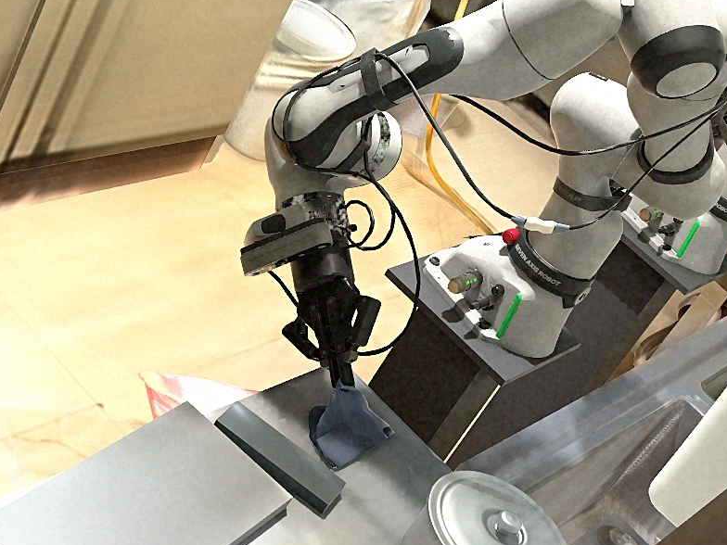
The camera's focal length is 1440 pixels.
So is the blue-grey whetstone seen at [316, 485] further from the camera than 4 meters, would you say?
Answer: no
For this image, is the camera closer to the spot at [609, 492] or not, when compared with the blue rag seen at [346, 436]?
Answer: no
Less than 5 meters between the lens and the spot at [416, 381]?
Answer: yes
Is the gap between the camera and the grey chopping board seen at [184, 513] smaller than 0.6 meters?
Answer: no
depth check: the spot at [676, 273] beyond the spot at [657, 21]?
Answer: yes
Depth to the spot at [563, 302], please.
Answer: 2.02 meters
